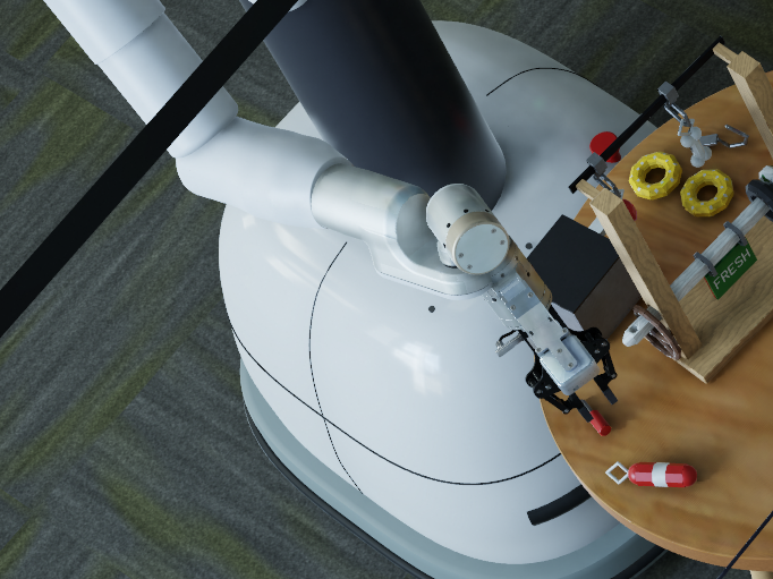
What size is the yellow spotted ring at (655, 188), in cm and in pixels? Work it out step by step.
Real span ~ 5.6 cm
Edge pixels: (636, 194), (674, 156)
Span in pixels = sqrt((674 - 636)**2 + (194 - 156)**2) = 54 px
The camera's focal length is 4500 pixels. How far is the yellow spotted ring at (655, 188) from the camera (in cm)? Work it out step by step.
Depth = focal length * real span / span in pixels = 4500 * 5.6 / 54 = 466.7 cm
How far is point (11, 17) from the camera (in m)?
6.168
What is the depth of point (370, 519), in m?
5.383
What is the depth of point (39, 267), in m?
3.216
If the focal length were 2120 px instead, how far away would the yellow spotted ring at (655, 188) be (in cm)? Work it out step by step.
Depth = focal length * real span / span in pixels = 2120 * 5.6 / 54 = 219.9 cm
